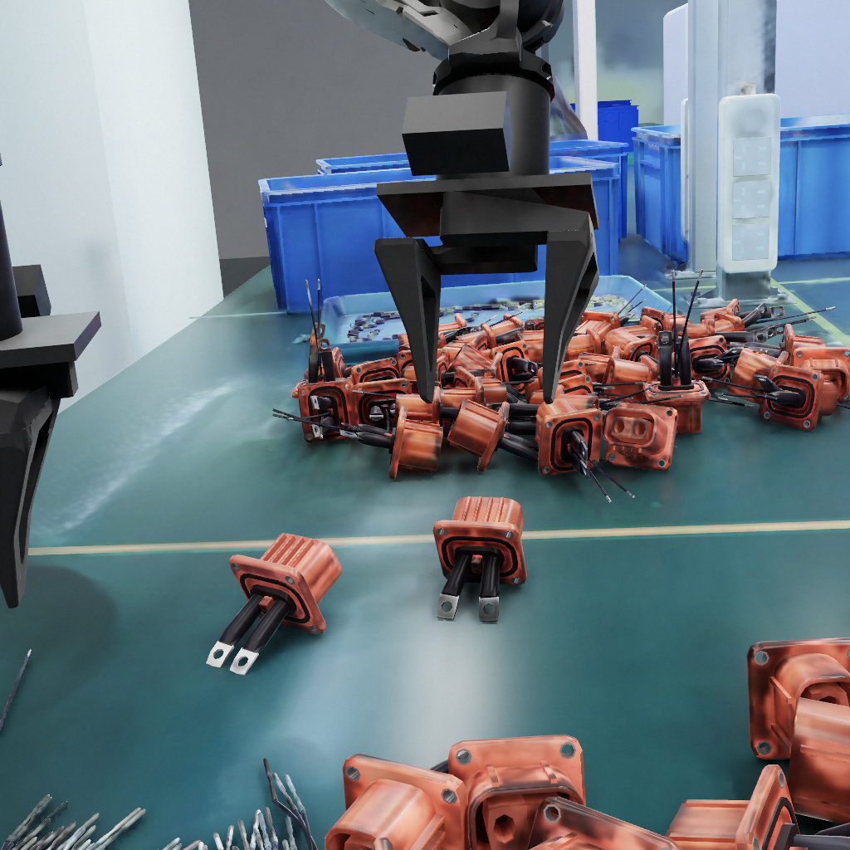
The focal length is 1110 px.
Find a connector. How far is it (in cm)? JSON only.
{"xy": [652, 431], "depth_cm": 64.2}
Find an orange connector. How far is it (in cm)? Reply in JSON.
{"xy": [497, 534], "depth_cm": 49.2}
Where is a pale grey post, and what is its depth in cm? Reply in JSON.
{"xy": [752, 36], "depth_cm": 104.4}
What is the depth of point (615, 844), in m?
0.284
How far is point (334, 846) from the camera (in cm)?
29.9
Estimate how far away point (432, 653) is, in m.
0.457
